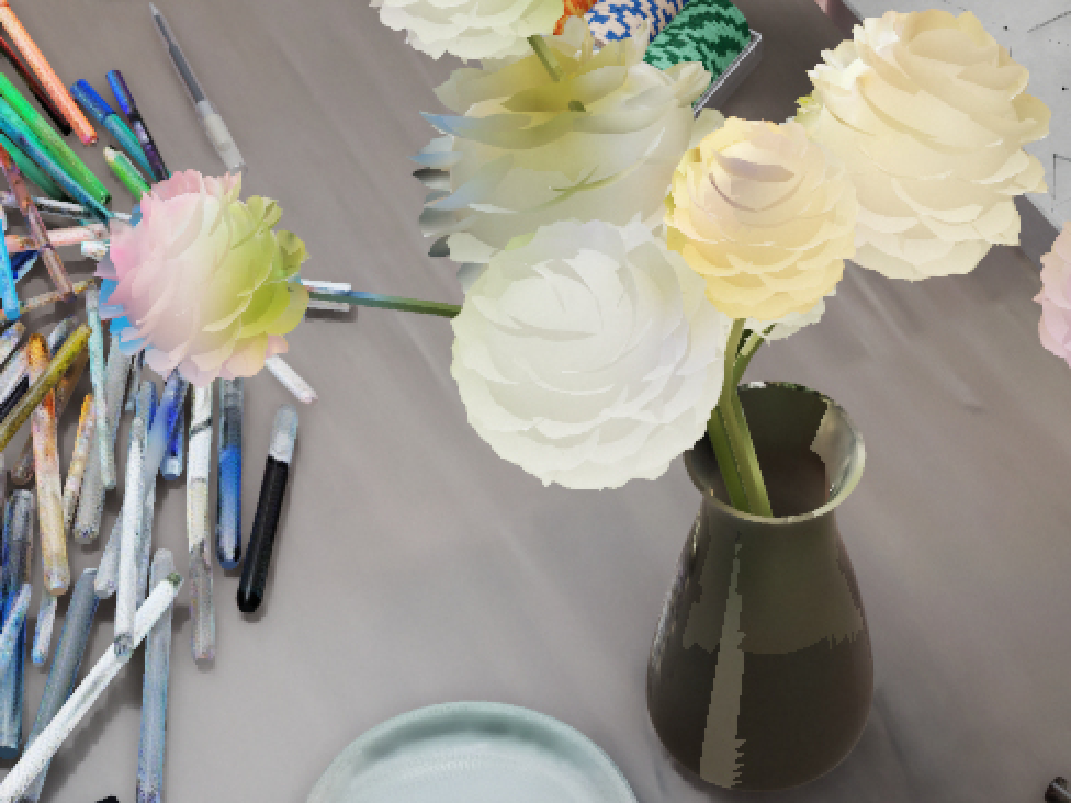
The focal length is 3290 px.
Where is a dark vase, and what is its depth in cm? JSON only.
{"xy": [775, 635], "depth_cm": 141.6}
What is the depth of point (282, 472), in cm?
159.1
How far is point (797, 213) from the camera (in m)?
1.274
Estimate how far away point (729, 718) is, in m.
1.451
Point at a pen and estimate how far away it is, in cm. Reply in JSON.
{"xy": [106, 457], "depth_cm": 158.4}
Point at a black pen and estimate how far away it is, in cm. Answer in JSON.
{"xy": [277, 439], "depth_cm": 160.2}
